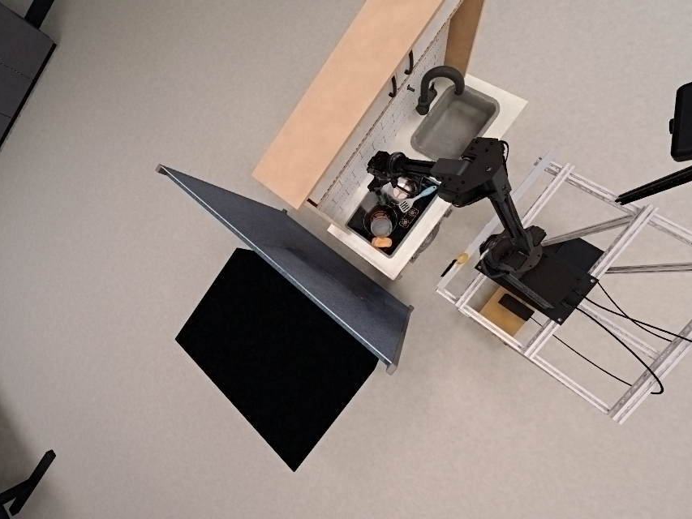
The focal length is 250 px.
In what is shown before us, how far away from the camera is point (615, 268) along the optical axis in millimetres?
896

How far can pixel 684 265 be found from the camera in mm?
668

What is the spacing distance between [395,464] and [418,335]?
72.0 centimetres

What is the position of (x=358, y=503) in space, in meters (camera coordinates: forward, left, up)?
(1.406, -0.067, -1.383)

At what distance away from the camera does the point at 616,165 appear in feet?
3.986

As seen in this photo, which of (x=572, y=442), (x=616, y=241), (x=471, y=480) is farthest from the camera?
(x=471, y=480)

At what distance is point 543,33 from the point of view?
1.343 metres

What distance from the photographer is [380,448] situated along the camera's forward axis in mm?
1397

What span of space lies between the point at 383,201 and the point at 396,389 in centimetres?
111.7

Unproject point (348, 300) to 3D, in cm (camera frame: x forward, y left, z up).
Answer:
(84.7, -0.7, -13.8)

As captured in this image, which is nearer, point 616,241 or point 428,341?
point 616,241

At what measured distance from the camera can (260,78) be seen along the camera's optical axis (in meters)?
1.803

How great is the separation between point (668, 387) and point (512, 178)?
3.862 feet

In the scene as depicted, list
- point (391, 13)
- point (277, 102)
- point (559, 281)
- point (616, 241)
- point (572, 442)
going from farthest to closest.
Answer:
point (277, 102), point (572, 442), point (616, 241), point (559, 281), point (391, 13)

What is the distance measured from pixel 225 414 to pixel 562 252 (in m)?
2.082

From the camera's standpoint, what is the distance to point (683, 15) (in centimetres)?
119.0

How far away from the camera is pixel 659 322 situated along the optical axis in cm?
112.8

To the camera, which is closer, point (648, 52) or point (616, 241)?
point (616, 241)

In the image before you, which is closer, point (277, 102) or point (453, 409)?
point (453, 409)

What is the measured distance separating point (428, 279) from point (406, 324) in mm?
451

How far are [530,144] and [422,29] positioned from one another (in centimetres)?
131.1

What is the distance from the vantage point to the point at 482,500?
125.3 centimetres

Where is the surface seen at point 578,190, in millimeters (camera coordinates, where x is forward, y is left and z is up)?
(1247, -1180, 351)
